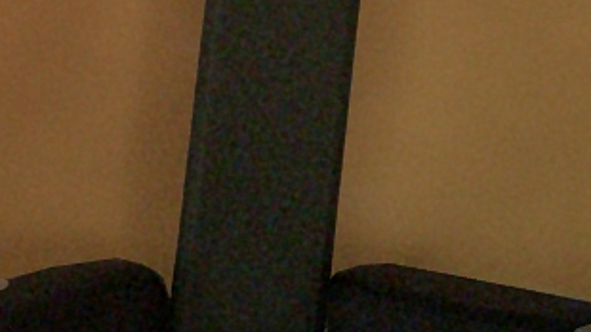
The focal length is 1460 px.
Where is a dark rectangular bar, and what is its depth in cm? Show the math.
Location: (281, 73)
Opposite edges: (189, 141), (343, 158)
Size in pixels = sqrt((343 - 189)^2 + (158 - 141)^2) = 155 px
Real size ≈ 2.0 cm
Distance = focal length * real size / size in pixels = 1460 * 2.0 / 155 = 18.8 cm
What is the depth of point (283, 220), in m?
0.18
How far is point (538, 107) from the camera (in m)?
0.24
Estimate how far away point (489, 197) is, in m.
0.24
